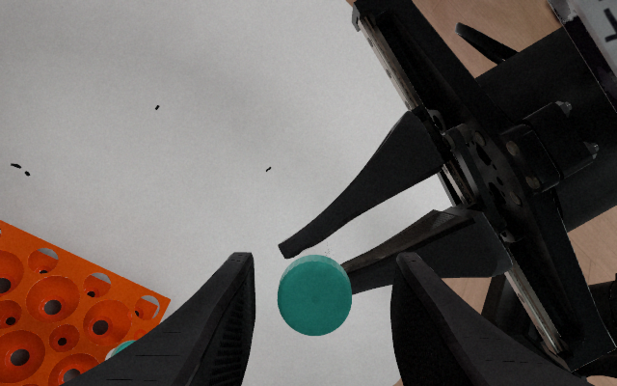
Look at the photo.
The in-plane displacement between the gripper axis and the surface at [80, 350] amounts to 15 cm left and 13 cm down.
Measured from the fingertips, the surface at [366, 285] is 4 cm away.
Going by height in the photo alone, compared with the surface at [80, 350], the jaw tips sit higher.
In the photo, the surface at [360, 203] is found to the right of the gripper.
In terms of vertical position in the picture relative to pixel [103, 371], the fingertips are further up.
